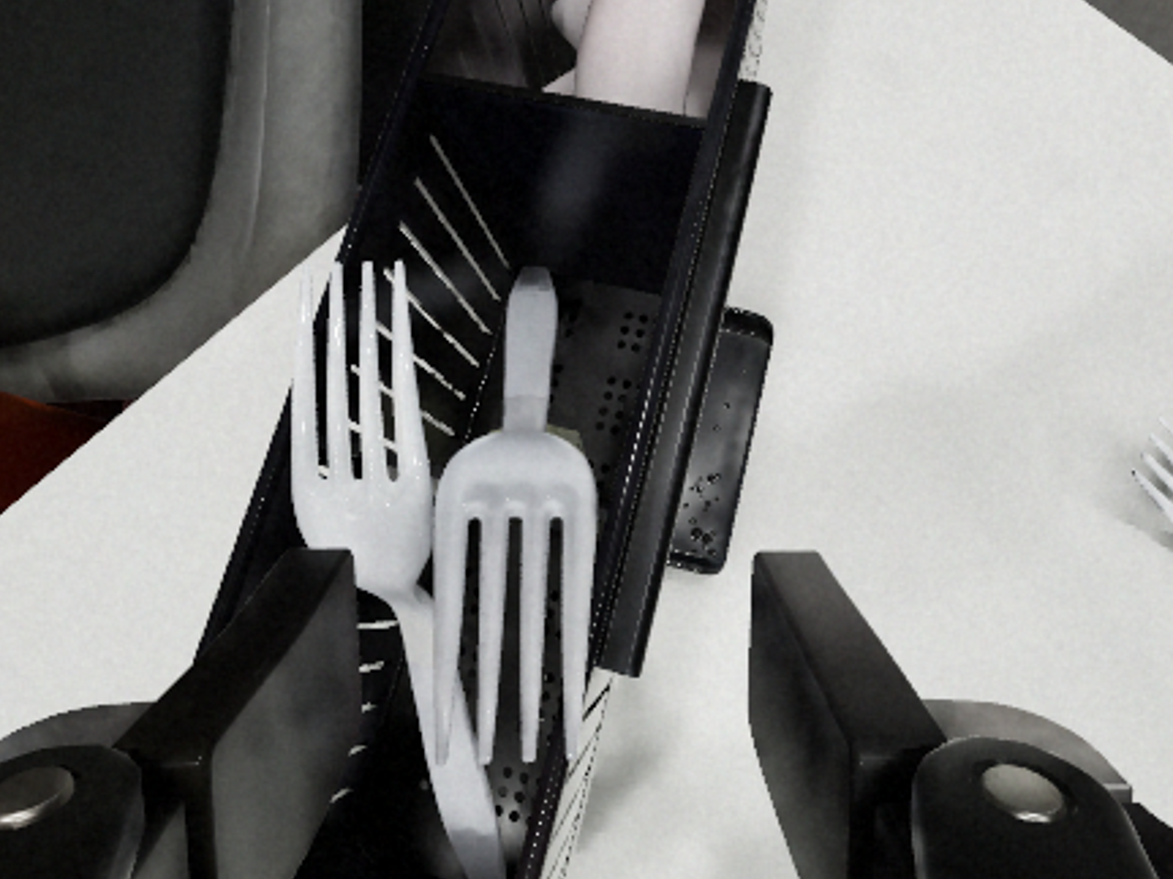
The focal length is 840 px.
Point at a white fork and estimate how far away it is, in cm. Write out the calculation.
Pixel: (518, 458)
Endpoints: (435, 515), (596, 515)
Apparent span = 596 − 435 = 161 px
Physical span ≈ 2.5 cm
Distance from the camera = focal length × physical span ÷ apparent span = 840 × 2.5 ÷ 161 = 13.0 cm
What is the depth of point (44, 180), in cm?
55.9
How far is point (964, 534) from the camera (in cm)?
23.5
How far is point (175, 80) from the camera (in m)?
0.55
